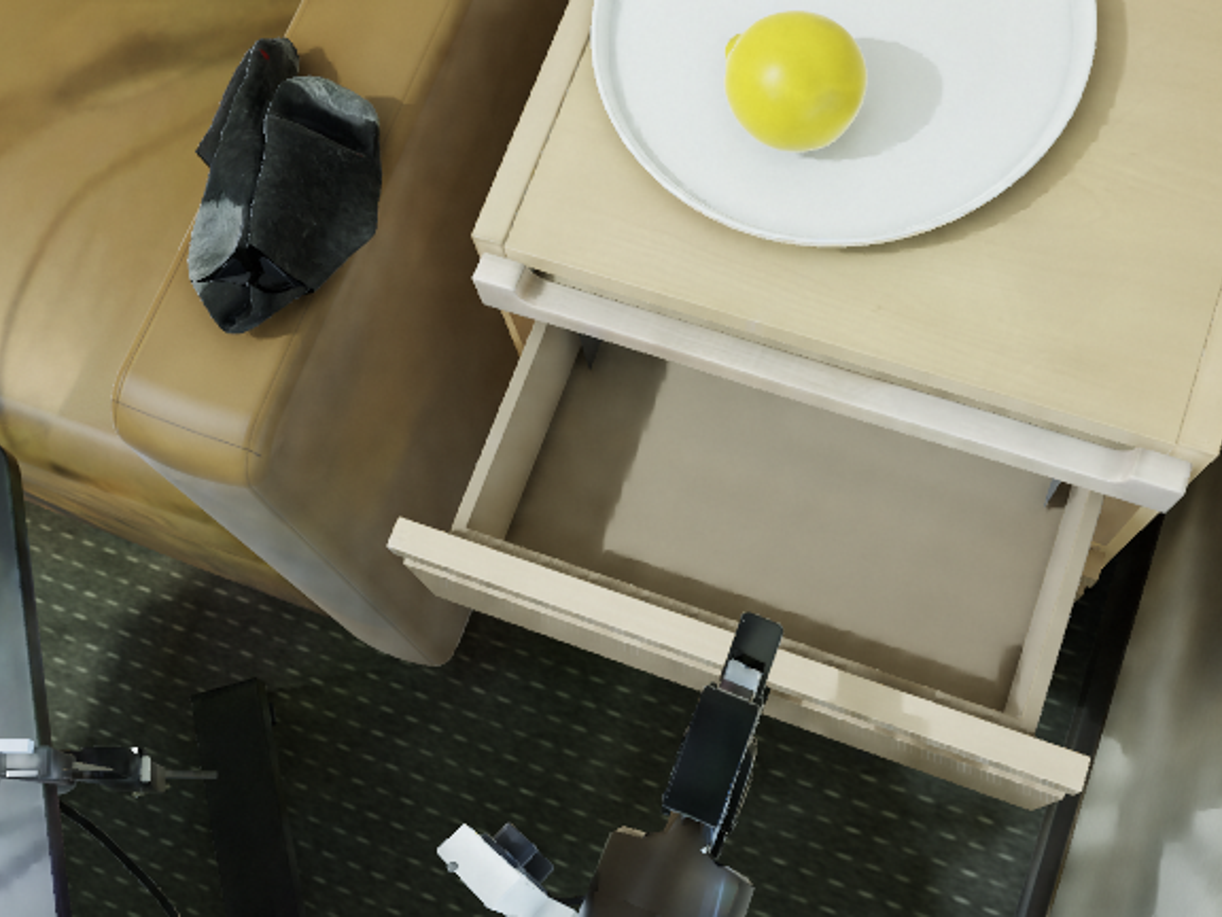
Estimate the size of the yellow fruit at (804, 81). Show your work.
Actual span ≈ 7.2 cm
Endpoints: (723, 81), (867, 81)
Span in the image = 867 - 723 = 144 px
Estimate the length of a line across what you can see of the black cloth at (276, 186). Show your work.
Actual span ≈ 9.8 cm
Endpoints: (208, 181), (379, 195)
Span in the image = sqrt((379 - 208)^2 + (195 - 181)^2) = 172 px
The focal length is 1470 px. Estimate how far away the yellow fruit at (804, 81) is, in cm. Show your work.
Depth = focal length * actual span / span in the image = 1470 * 7.2 / 144 = 73.5 cm
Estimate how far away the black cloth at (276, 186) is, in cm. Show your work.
Depth = focal length * actual span / span in the image = 1470 * 9.8 / 172 = 83.8 cm
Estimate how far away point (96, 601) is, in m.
1.565
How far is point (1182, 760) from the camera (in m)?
0.986
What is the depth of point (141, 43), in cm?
121.0
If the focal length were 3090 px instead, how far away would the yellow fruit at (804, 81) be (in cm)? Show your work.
Depth = focal length * actual span / span in the image = 3090 * 7.2 / 144 = 154.5 cm
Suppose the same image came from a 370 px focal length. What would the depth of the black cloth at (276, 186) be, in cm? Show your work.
Depth = focal length * actual span / span in the image = 370 * 9.8 / 172 = 21.1 cm
